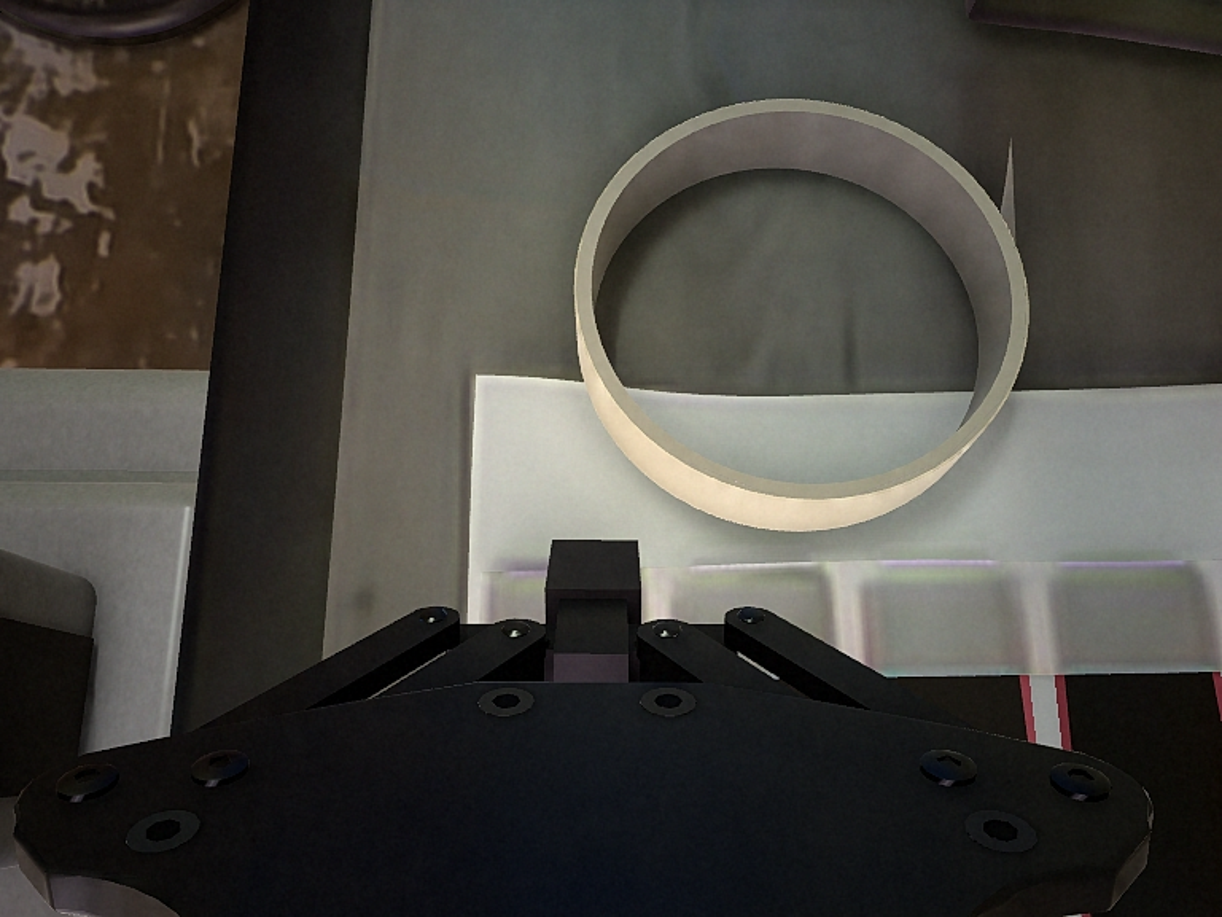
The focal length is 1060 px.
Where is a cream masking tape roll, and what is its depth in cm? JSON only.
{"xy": [930, 191], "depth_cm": 21.3}
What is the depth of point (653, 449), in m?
0.188
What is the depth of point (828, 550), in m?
0.200
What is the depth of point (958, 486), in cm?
20.4
